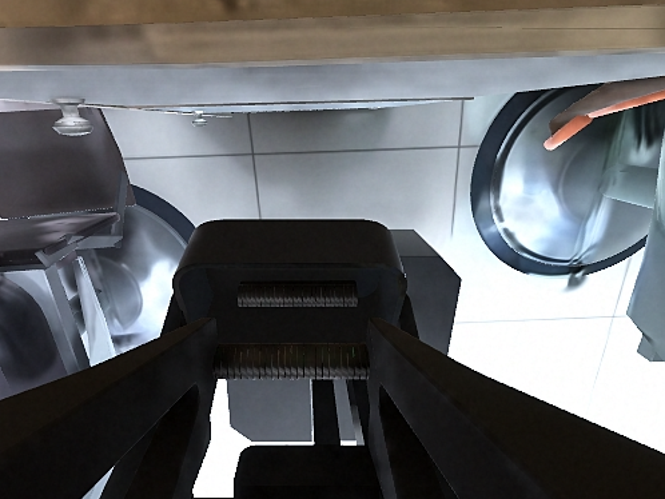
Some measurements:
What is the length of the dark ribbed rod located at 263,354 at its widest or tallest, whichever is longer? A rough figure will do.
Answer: 3 cm.
